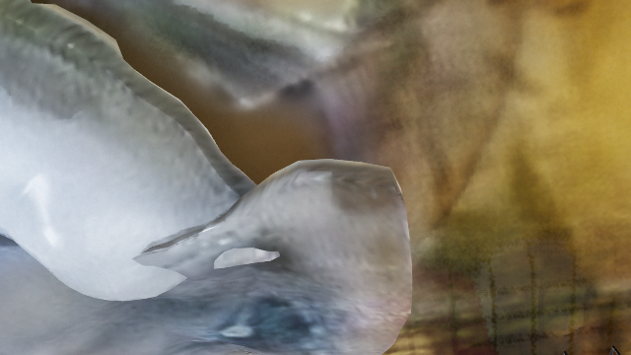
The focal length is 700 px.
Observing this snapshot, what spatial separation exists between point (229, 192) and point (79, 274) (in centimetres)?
3.5

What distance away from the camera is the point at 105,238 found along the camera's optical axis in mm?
141

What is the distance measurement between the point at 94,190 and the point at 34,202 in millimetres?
12

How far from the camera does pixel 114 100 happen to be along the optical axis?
14.4 centimetres

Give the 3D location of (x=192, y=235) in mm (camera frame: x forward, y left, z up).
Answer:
(145, 25, -12)

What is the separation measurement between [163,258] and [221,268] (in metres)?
0.013

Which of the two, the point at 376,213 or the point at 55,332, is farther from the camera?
the point at 55,332

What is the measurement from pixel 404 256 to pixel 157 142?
0.184 ft

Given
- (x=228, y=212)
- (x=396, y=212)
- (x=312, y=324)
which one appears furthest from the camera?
(x=312, y=324)

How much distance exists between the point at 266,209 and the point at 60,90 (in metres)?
0.048

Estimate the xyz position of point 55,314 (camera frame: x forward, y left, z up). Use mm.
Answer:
(160, 59, -31)

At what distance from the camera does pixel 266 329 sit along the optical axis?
167 mm

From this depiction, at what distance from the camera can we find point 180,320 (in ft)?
0.546

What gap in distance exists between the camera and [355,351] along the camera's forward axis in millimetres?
170

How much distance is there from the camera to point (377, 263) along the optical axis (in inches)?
5.31

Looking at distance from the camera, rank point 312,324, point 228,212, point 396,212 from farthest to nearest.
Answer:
point 312,324, point 228,212, point 396,212

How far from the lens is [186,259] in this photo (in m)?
0.146

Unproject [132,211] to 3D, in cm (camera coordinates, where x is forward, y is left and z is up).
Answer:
(14.4, 3.7, -0.7)

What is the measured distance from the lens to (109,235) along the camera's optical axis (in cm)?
14.2

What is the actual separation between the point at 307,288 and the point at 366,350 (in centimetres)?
2.6

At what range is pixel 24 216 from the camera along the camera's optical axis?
14.1cm

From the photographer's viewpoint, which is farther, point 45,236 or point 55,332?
point 55,332
